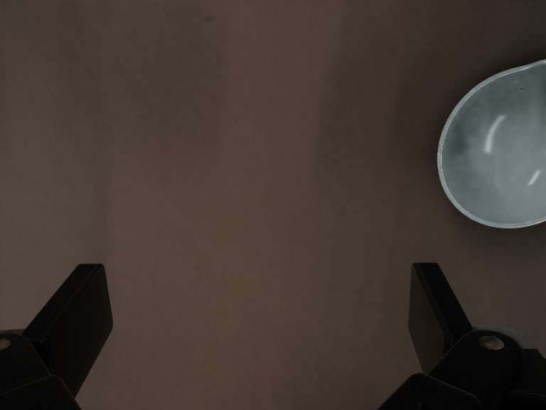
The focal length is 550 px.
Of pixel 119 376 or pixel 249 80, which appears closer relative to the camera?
pixel 249 80

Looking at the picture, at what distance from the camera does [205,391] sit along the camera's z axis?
0.292 m

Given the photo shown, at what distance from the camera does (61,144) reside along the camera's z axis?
0.245 metres

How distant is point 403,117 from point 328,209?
0.177 feet

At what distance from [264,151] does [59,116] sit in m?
0.092

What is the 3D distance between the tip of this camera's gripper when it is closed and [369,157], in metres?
0.102

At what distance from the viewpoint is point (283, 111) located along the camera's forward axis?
9.42 inches

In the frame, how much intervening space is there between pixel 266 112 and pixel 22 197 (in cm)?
12.1

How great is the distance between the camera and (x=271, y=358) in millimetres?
284

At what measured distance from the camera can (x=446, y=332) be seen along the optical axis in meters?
0.115

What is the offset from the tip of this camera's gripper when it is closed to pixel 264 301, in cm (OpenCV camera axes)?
(-0.1, 2.7, 10.6)

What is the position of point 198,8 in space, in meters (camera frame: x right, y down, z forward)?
(-0.031, -0.081, 0.225)

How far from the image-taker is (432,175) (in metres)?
0.249

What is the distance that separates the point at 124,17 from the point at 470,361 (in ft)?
0.628

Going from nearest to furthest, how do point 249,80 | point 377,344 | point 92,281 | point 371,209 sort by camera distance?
point 92,281
point 249,80
point 371,209
point 377,344

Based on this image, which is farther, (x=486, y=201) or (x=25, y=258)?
(x=25, y=258)

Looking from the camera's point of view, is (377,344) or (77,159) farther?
(377,344)

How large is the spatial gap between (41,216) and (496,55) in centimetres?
21.7

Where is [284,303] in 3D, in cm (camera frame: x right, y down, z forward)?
(0.6, 4.9, 27.3)

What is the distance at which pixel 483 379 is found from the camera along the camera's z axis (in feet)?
0.317

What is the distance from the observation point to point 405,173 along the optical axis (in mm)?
249

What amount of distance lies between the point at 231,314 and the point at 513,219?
14.0cm

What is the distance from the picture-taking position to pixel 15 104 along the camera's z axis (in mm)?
239

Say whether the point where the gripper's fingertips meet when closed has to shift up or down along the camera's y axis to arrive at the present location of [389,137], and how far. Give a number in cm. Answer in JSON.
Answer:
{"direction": "up", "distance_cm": 5.1}

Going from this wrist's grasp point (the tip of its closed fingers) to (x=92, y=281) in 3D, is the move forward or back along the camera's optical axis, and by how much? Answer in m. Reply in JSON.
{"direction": "back", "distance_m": 0.023}

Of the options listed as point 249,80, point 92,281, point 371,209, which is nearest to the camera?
point 92,281

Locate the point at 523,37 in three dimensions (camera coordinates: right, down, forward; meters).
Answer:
(0.105, -0.070, 0.228)
